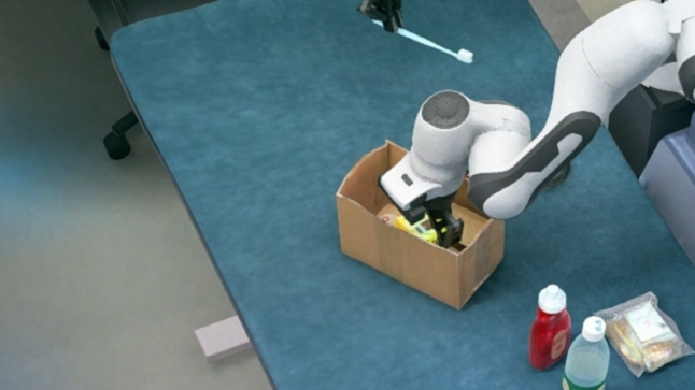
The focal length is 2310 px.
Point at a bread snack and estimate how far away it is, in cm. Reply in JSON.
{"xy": [638, 330], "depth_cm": 362.7}
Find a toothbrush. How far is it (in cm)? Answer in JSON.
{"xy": [462, 57], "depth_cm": 380.7}
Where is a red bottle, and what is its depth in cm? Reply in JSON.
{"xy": [556, 337], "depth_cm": 357.9}
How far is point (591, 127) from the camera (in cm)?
333.2
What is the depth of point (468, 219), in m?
3.724
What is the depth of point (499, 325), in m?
3.692
